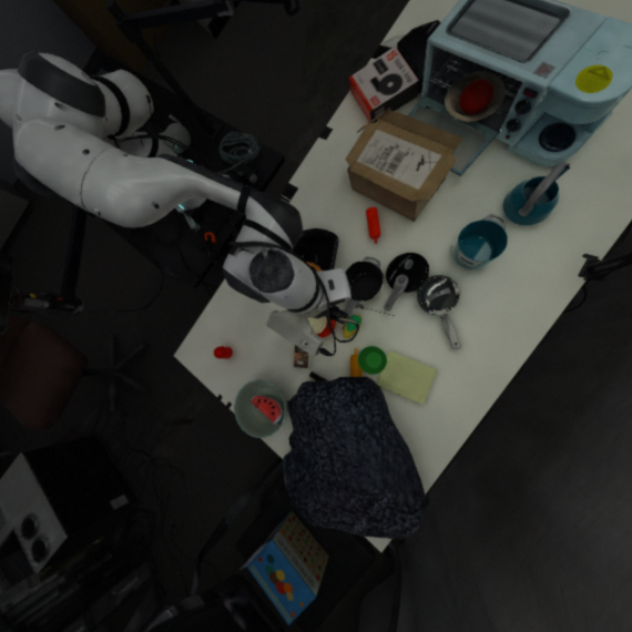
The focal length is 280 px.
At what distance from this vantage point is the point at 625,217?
2.351ft

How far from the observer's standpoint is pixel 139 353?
1982 mm

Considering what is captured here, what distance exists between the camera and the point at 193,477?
1.754 meters

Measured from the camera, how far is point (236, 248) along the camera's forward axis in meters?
0.479

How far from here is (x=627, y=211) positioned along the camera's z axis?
718mm

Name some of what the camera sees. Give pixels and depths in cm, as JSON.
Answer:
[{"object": "boxy appliance", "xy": [70, 512], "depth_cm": 152.6}, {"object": "teal pot", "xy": [471, 248], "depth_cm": 80.0}, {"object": "reddish-brown chair", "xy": [39, 356], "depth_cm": 145.6}]

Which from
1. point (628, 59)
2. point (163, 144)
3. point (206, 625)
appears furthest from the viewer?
point (206, 625)

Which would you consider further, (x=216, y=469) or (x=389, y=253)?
(x=216, y=469)

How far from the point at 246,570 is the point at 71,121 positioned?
6.988ft

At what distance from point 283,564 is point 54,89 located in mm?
1372

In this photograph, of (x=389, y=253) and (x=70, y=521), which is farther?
(x=70, y=521)

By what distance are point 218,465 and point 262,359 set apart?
47.78 inches

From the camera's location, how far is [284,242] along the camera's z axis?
48.6 cm

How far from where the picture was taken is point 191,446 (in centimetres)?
179.2

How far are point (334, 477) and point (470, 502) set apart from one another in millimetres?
696

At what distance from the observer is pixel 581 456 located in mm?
713

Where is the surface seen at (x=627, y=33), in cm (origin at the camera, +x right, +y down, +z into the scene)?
(63.7, -57.7, 59.0)

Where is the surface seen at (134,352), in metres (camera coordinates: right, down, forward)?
(-1.305, 0.264, 1.964)
